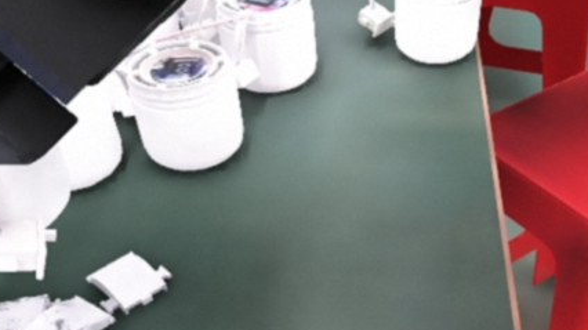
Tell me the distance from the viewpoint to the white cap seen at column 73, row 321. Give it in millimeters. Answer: 300 millimeters
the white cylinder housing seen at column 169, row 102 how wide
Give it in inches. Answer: 2.1 inches
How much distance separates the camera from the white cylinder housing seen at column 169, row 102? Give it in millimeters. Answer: 365 millimeters
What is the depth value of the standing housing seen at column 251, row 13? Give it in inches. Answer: 16.4 inches
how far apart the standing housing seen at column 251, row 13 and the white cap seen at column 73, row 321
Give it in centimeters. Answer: 20.3 centimeters
